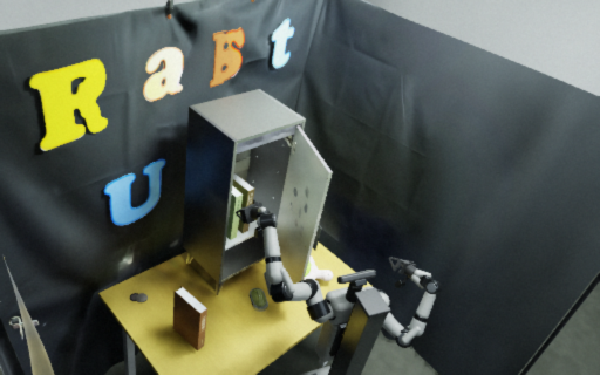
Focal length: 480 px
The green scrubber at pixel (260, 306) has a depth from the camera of 244 cm.
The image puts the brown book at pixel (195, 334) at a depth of 215 cm.
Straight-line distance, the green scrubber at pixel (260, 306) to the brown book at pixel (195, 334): 40 cm.
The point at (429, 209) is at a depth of 280 cm.
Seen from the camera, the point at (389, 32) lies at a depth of 256 cm.
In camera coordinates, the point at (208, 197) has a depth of 219 cm.
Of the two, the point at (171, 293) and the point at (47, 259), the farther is the point at (171, 293).
